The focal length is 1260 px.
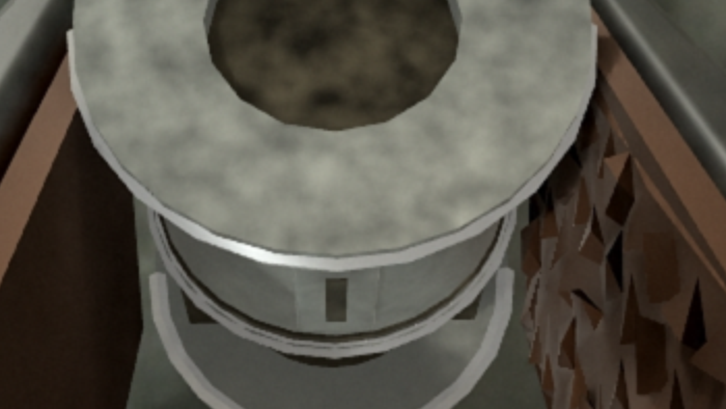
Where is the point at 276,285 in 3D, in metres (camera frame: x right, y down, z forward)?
(-0.005, 0.005, 0.073)

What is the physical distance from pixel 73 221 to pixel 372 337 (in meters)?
0.022

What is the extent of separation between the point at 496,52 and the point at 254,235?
0.017m

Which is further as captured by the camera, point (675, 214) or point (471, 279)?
point (471, 279)

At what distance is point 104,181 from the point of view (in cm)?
7.6

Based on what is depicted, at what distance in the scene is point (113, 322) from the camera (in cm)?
7.8

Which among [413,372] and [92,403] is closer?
[92,403]

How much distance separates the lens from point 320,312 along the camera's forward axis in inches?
2.88

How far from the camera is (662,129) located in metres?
0.063

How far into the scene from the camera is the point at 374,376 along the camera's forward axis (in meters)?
0.095

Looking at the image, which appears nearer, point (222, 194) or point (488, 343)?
point (222, 194)

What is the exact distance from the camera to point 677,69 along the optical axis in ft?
0.225

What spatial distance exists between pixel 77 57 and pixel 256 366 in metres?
0.035

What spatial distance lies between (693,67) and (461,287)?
2.1 cm

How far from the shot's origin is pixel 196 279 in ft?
0.265

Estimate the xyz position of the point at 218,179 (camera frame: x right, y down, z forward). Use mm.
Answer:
(-7, -1, 64)

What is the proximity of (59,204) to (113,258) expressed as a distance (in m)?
0.017

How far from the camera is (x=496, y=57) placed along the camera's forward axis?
0.068 m

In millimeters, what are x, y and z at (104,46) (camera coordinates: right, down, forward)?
(-14, -8, 68)

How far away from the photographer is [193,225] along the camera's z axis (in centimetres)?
6.4
